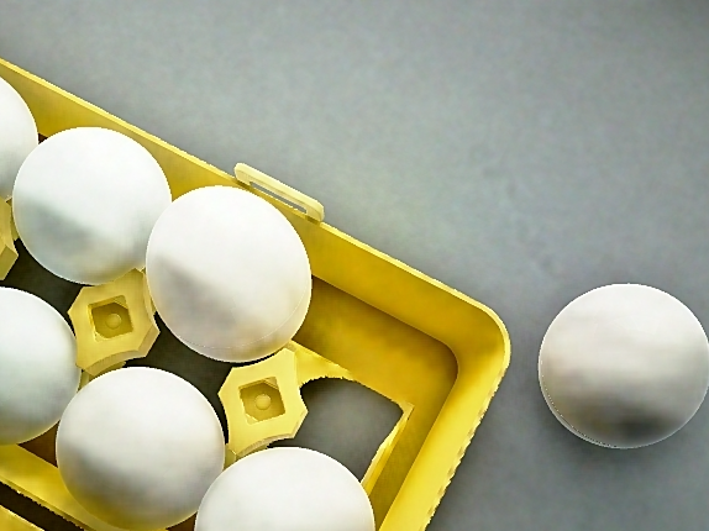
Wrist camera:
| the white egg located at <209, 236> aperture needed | 0.040 metres. |
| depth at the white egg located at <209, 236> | 0.224 metres. |
